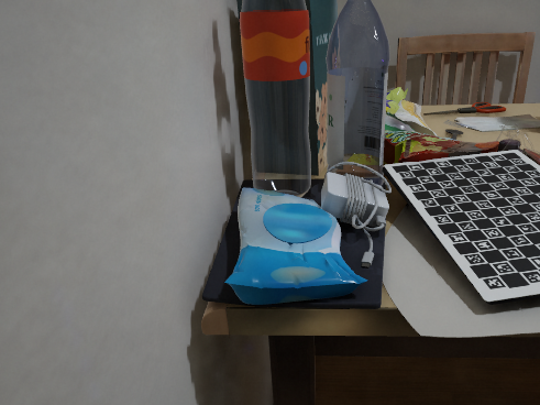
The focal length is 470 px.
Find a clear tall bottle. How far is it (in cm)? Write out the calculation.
Position in the image: (361, 56)
Endpoints: (326, 85), (387, 88)
Size in pixels = √((387 − 326)² + (88 − 85)²) = 61 px
Physical size ≈ 7.7 cm
Depth = focal length × physical size / size in pixels = 470 × 7.7 / 61 = 59.3 cm
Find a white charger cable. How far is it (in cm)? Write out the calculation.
Position in the image: (346, 195)
Endpoints: (321, 192), (388, 210)
Size in pixels = √((388 − 321)² + (210 − 192)²) = 69 px
Physical size ≈ 8.7 cm
Depth = focal length × physical size / size in pixels = 470 × 8.7 / 69 = 59.3 cm
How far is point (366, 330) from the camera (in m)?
0.46
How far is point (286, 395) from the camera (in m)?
0.55
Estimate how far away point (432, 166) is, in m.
0.65
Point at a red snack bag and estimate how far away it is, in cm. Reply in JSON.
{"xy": [432, 145], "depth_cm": 70.2}
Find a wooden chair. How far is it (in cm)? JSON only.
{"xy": [508, 44], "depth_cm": 166.2}
